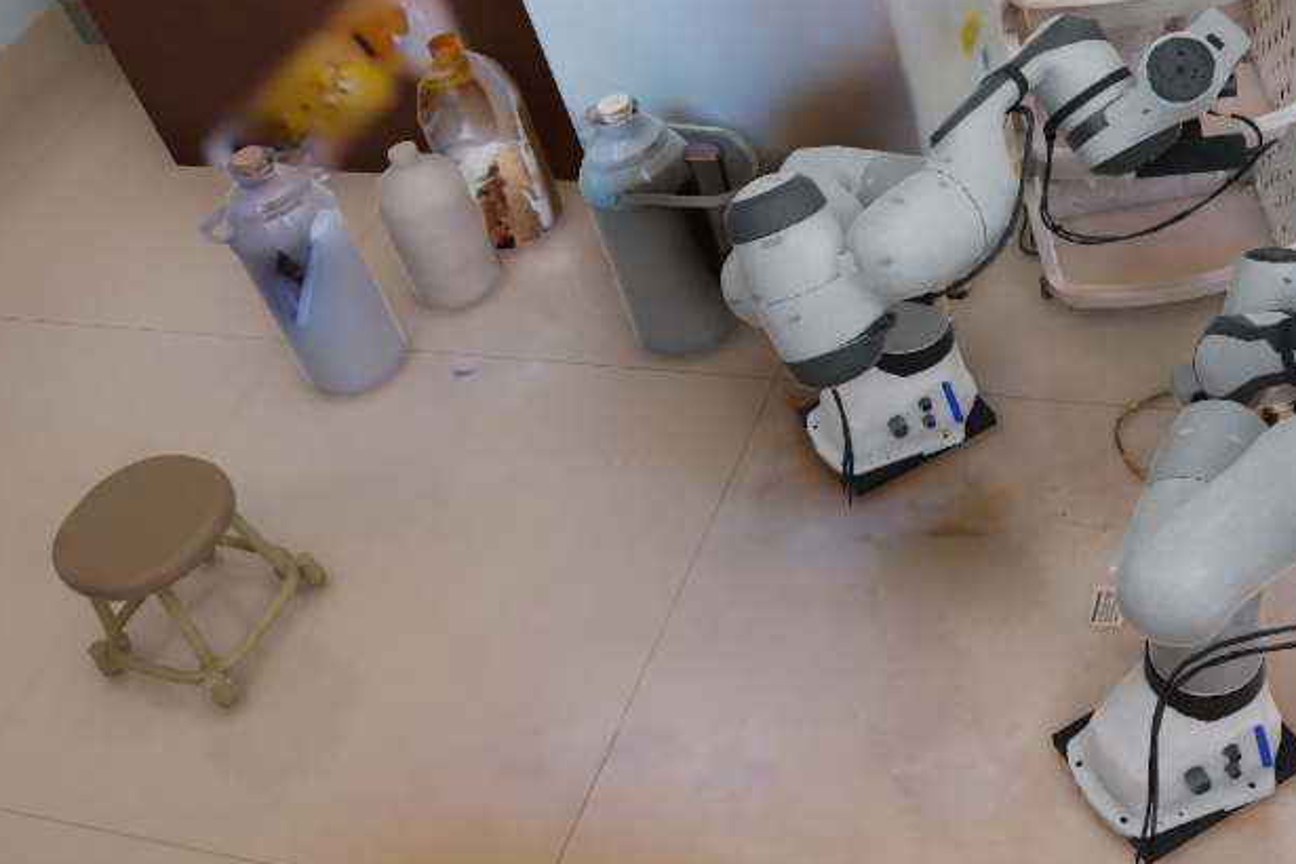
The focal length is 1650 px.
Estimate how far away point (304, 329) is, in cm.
230.0
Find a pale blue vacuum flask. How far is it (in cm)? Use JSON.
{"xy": [312, 304], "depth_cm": 227.2}
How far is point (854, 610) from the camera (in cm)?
193.5
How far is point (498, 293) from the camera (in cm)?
249.9
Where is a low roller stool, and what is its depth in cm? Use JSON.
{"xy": [140, 557], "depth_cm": 190.9}
